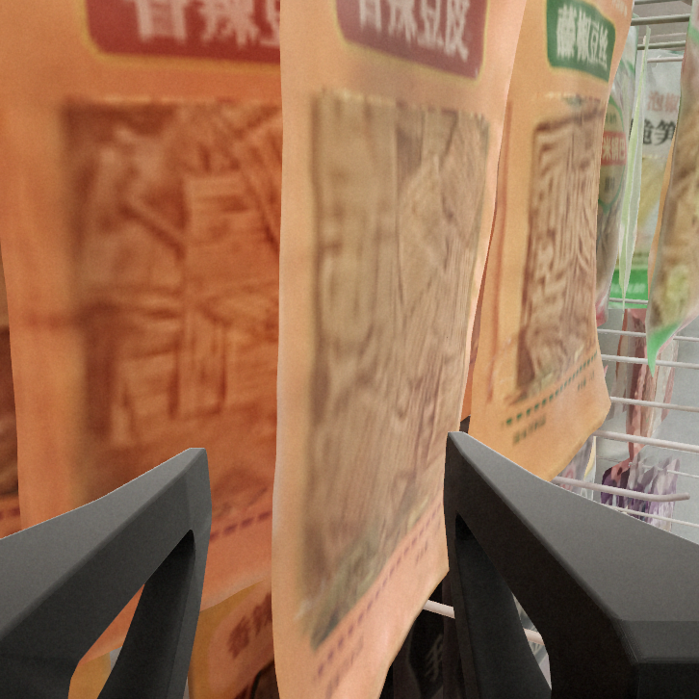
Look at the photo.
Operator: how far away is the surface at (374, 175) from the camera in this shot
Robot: 18.9 centimeters
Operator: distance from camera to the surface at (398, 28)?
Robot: 19.8 centimeters
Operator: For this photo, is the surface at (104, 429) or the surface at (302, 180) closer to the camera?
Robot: The surface at (302, 180)
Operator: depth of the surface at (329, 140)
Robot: 16.8 centimeters
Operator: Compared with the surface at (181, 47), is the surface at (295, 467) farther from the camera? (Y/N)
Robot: N
